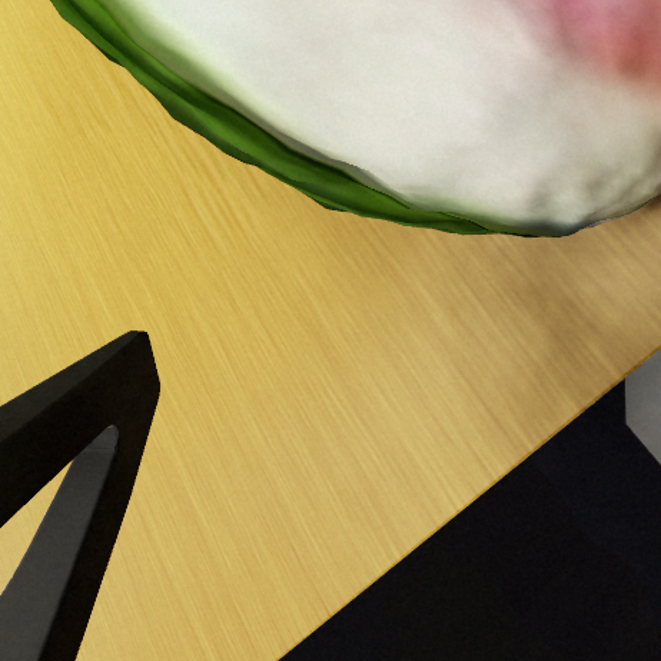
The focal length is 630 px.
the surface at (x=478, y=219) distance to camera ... 11 centimeters
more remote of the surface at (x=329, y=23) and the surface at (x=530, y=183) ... The surface at (x=530, y=183)
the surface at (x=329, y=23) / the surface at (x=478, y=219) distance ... 5 centimeters
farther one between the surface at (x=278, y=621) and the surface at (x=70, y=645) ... The surface at (x=278, y=621)
